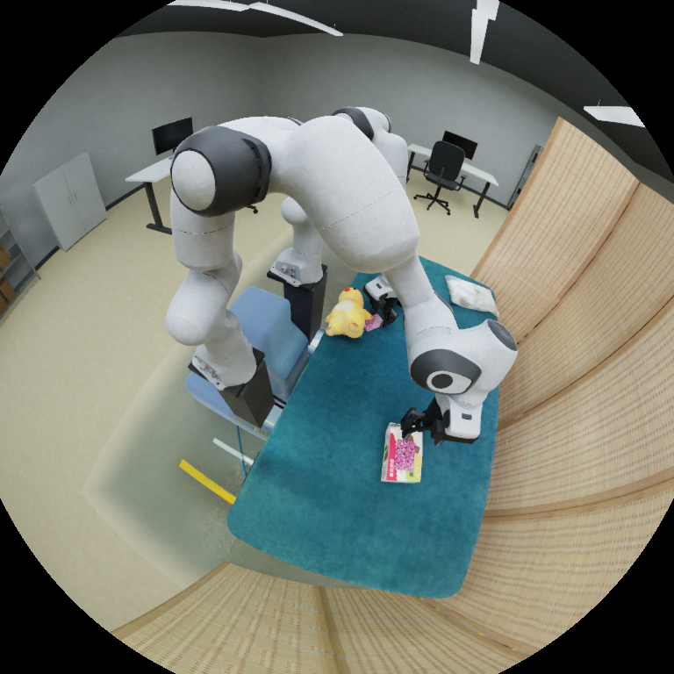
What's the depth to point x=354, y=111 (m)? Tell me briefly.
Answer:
Its depth is about 0.432m.
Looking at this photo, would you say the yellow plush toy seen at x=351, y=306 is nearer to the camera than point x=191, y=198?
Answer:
Nope.
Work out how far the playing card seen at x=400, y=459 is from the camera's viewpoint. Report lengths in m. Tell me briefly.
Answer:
It's roughly 0.632m from the lens.
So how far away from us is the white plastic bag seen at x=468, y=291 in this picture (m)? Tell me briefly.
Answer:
Close to 1.094m.
